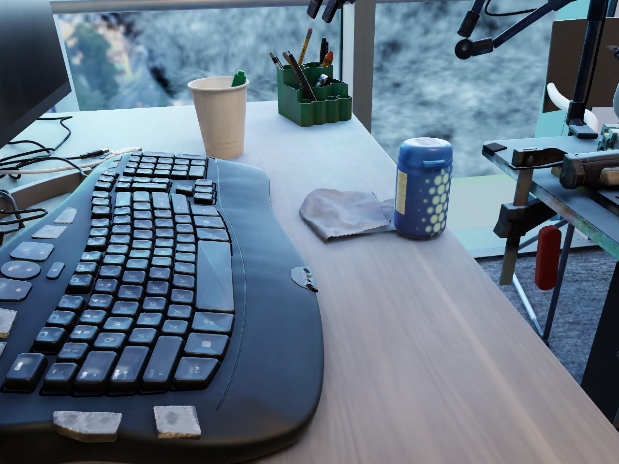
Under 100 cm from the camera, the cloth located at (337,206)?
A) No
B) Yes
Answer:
B) Yes
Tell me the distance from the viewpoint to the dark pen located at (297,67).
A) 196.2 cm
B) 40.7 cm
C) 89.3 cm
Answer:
C) 89.3 cm
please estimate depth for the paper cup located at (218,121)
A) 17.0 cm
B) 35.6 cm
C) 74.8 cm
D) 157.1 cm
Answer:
C) 74.8 cm
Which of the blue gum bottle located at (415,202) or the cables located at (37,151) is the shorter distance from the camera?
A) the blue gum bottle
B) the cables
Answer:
A) the blue gum bottle
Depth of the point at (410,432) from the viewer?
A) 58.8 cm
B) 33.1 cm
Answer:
B) 33.1 cm
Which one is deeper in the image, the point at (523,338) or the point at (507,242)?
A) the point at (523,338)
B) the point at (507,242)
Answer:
B) the point at (507,242)
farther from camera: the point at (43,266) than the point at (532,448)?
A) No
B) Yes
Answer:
B) Yes
